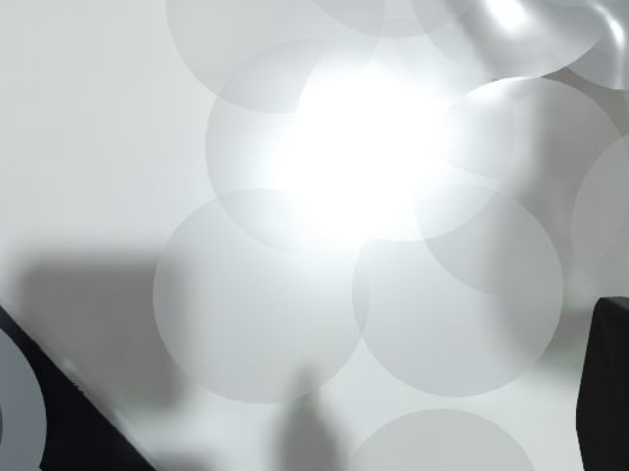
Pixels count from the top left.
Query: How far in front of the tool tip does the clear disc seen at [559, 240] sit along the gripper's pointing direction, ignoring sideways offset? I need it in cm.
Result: 16.8 cm
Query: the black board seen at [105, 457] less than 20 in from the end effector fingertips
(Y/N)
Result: Y
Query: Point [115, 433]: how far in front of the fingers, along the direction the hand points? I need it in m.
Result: 0.138 m
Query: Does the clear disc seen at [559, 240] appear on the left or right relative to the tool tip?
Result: right
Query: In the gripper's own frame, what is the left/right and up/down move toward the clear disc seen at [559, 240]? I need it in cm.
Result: 7.3 cm to the right, 7.2 cm down
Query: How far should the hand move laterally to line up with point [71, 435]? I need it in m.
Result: 0.067 m to the left
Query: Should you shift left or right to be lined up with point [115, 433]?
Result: left
